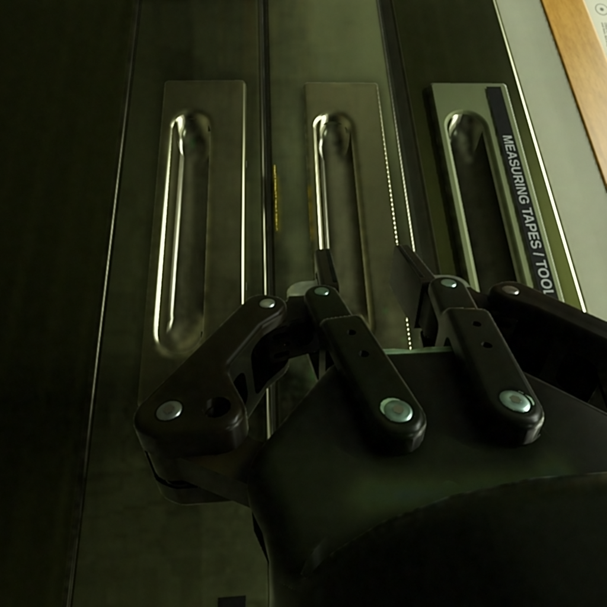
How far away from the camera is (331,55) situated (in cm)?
24.8

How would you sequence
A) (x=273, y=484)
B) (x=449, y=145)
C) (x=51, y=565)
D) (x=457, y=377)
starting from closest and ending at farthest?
(x=273, y=484) → (x=457, y=377) → (x=51, y=565) → (x=449, y=145)

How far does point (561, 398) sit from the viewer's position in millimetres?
79

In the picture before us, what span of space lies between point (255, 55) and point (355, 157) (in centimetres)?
10.5

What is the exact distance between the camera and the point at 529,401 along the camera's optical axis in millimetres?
70

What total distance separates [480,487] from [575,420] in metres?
0.029

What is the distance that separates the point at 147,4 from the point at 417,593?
348 millimetres

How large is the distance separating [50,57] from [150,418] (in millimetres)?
281

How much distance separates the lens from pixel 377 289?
19.3 centimetres

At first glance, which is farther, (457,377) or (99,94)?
(99,94)

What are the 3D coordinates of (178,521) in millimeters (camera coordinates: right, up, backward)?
(-57, -99, -159)

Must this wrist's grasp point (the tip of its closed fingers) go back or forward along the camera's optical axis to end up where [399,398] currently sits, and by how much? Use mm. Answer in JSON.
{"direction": "back", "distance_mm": 92}

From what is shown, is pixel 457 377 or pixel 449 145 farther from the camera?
pixel 449 145

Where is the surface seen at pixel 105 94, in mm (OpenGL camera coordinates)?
(-128, 135, -227)

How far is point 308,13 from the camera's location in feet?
0.848

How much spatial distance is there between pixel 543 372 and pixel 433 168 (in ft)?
0.508

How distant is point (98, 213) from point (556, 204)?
0.911 ft

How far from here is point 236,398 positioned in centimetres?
7.9

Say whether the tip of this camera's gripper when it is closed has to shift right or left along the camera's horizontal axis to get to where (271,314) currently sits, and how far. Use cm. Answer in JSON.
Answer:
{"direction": "left", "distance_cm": 3.6}

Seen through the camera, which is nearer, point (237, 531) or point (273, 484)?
point (273, 484)

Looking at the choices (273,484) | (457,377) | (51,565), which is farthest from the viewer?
(51,565)

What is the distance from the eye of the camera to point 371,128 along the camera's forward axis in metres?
0.224

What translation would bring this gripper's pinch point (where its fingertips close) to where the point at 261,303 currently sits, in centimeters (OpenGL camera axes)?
(-3.9, -1.8, 5.1)

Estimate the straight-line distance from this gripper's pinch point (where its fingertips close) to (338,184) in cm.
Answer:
8.8

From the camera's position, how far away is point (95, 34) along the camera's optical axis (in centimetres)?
24.2

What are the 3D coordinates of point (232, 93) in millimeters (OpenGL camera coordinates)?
(-45, 134, -225)

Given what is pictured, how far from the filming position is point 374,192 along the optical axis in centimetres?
21.1
